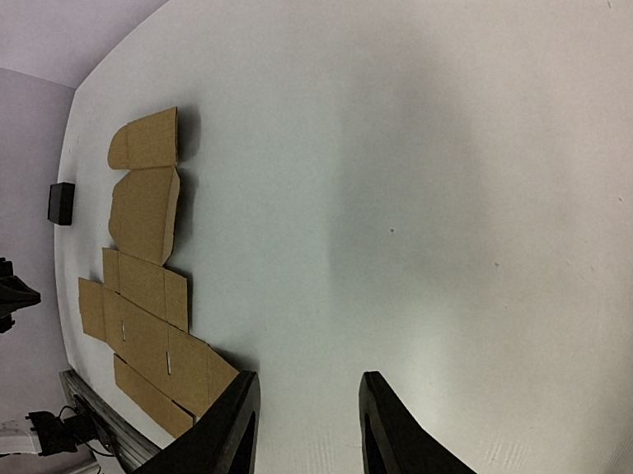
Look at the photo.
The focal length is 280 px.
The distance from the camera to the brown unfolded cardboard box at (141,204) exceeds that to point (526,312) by fourteen centimetres.
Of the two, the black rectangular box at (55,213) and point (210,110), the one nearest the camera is point (210,110).
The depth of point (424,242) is sixteen centimetres.
